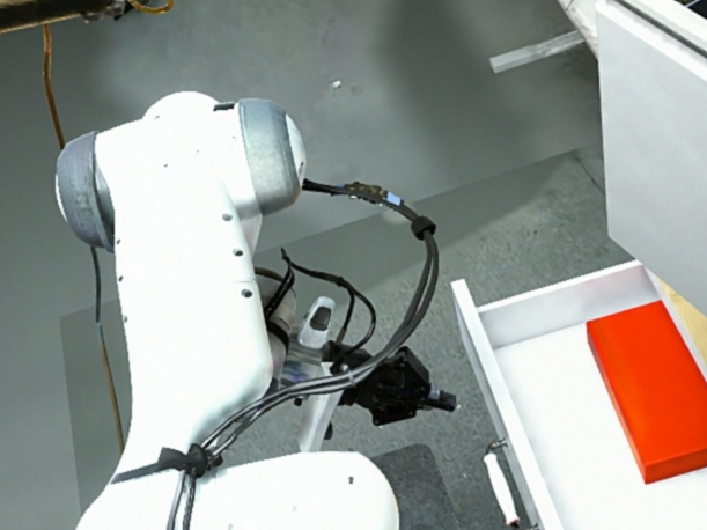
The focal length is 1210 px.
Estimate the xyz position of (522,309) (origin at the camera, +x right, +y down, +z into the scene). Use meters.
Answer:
(0.230, 0.061, 1.641)

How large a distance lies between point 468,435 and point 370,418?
0.708 ft

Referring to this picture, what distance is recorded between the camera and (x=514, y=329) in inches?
65.62

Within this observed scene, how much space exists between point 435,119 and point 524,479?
185.9 cm

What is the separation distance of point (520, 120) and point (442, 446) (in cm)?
100.1

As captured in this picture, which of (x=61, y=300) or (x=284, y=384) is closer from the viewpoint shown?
(x=284, y=384)

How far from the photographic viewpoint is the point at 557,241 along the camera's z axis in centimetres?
280.4

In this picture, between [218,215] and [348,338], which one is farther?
[348,338]

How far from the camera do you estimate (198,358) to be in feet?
2.977

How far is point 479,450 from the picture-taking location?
8.077 ft

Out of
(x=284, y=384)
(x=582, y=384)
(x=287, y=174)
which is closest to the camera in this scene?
(x=287, y=174)

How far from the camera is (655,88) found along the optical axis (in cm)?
92.8

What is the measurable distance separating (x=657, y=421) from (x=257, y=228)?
1.950 feet

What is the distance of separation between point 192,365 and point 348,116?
7.860ft

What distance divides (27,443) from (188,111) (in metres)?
1.835

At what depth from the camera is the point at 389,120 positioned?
10.521 ft

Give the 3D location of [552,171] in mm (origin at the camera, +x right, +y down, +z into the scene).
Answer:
(489, -229, 2960)

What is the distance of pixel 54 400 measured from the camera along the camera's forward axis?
277.4 centimetres

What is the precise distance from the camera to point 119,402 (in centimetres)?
273.4

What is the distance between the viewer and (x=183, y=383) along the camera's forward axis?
35.65 inches

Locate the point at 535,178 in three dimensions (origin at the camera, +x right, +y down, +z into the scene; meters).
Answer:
(0.446, -0.212, 2.955)

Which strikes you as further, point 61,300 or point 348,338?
point 61,300

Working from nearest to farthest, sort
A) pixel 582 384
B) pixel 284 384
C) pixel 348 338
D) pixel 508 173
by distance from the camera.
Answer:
pixel 284 384 → pixel 582 384 → pixel 348 338 → pixel 508 173
